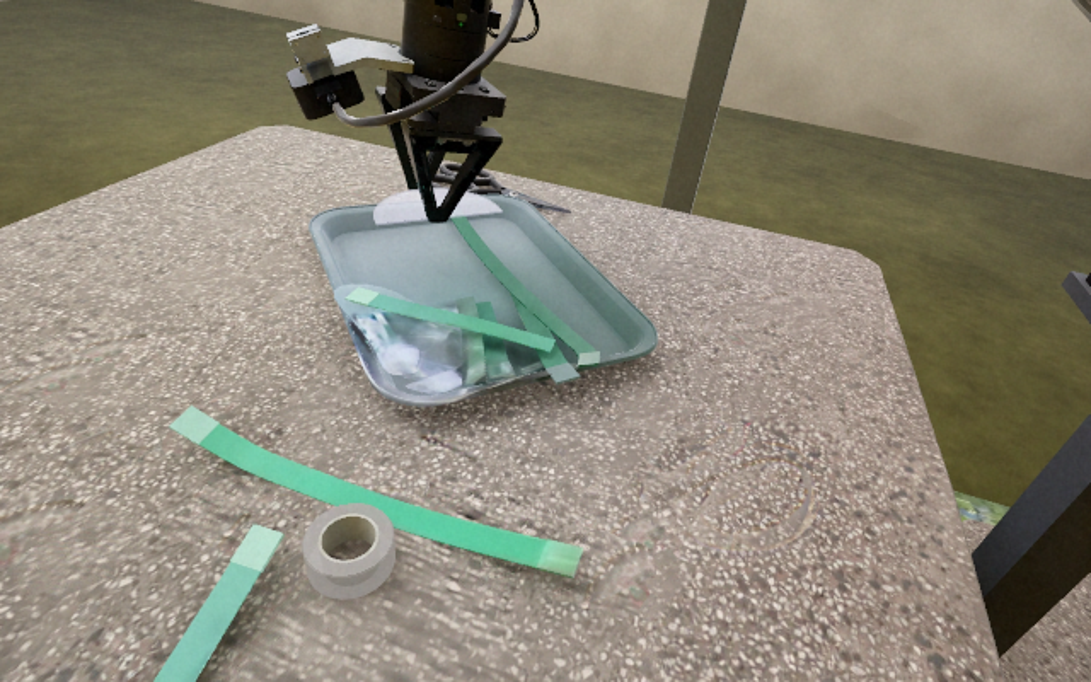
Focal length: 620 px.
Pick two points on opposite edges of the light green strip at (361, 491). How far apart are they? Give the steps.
Physical size ~ 22.8 cm
Opposite edges: (172, 423), (576, 569)
Size in pixels = sqrt((576 - 172)**2 + (569 - 423)**2) = 430 px
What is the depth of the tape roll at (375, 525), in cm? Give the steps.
Physical size ~ 4.4 cm
Opposite edges: (342, 504), (357, 598)
Size in pixels = sqrt((357 - 342)**2 + (598 - 504)**2) = 95 px
Depth = focal length * physical size / size in pixels = 620 * 4.4 / 95 = 28.7 cm
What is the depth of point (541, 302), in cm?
49.1
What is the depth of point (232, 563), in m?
0.278
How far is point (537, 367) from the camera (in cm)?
43.5
